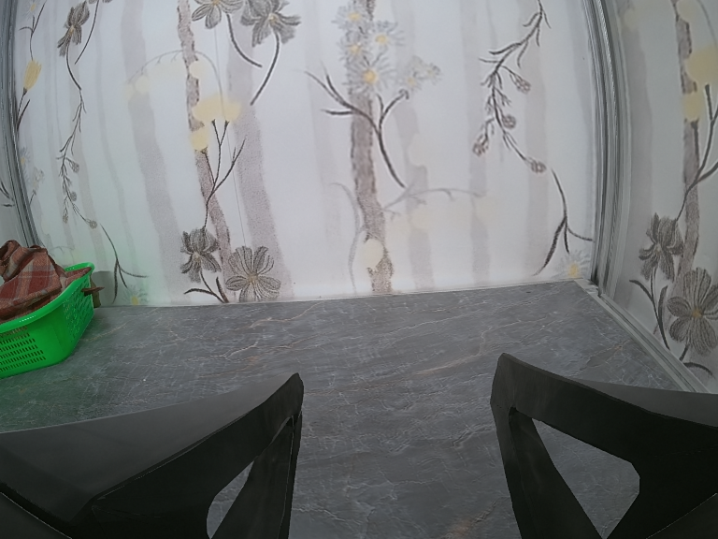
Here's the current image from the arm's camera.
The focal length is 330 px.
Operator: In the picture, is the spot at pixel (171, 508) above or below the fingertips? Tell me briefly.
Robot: In the picture, the spot at pixel (171, 508) is below the fingertips.
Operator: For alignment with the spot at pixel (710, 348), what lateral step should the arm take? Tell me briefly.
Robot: Close to 15.9 inches right.
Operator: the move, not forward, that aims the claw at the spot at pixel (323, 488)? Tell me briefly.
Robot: 1.4 inches left and 5.7 inches down.
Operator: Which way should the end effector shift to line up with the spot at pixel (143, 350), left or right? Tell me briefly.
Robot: Pretty sure it's left.
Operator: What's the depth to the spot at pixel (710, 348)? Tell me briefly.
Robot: It's roughly 9.0 inches from the lens.
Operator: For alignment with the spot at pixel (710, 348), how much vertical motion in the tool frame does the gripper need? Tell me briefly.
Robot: I'd say 3.4 inches down.
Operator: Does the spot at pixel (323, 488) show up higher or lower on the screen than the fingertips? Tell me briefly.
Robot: The spot at pixel (323, 488) is lower in the 2D image.
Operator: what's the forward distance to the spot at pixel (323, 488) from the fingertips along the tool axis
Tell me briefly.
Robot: The spot at pixel (323, 488) is 3.6 inches ahead.
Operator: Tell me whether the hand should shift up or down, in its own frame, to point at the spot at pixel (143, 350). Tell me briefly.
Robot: Go down.
